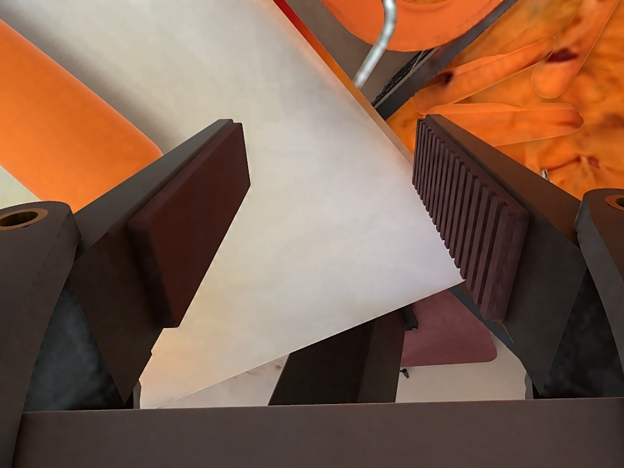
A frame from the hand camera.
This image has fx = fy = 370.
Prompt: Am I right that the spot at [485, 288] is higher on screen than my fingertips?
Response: No

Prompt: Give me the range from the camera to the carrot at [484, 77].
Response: 33.2 cm

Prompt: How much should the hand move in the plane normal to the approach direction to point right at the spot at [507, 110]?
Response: Right: 15.7 cm, then down: 2.9 cm

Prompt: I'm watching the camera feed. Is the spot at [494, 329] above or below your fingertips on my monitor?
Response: Below

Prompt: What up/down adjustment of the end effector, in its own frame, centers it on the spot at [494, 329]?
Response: Down: 28.3 cm

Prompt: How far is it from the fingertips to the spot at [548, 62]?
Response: 29.2 cm

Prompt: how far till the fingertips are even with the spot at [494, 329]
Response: 21.7 cm

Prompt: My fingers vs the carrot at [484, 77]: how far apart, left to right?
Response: Right: 13.6 cm

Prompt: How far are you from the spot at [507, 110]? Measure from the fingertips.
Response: 27.3 cm

